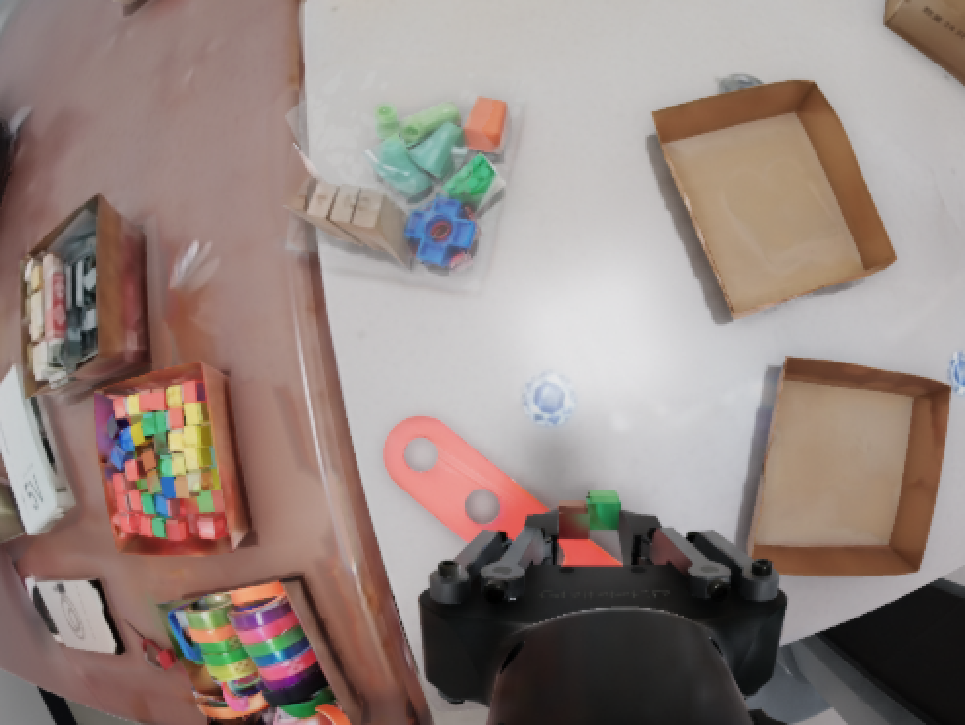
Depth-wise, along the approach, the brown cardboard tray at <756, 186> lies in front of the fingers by 89 mm.
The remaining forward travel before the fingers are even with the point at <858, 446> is 80 mm.
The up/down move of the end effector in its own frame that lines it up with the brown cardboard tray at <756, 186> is 189 mm up.
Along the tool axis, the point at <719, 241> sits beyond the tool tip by 87 mm.
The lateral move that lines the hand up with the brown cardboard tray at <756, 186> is 121 mm right.
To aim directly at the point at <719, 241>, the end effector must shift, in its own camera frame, up.
